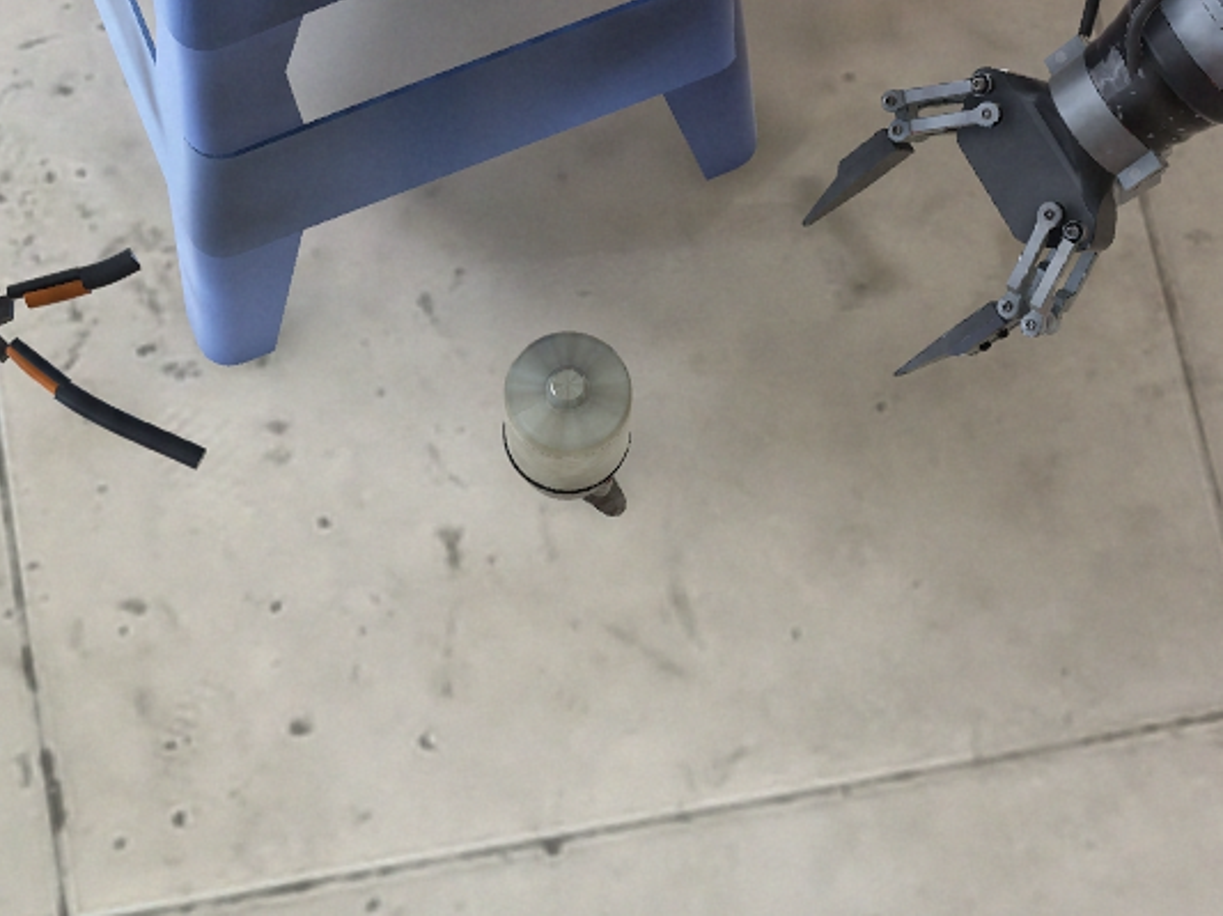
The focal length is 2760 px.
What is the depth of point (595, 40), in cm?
120.9
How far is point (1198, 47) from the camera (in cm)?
112.2
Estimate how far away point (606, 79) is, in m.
1.244
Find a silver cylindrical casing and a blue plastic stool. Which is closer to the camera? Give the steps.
Silver cylindrical casing: at (588, 421), depth: about 123.6 cm
Blue plastic stool: at (219, 49), depth: about 111.1 cm
Compare the depths: 111.1 < 123.6
Closer: blue plastic stool
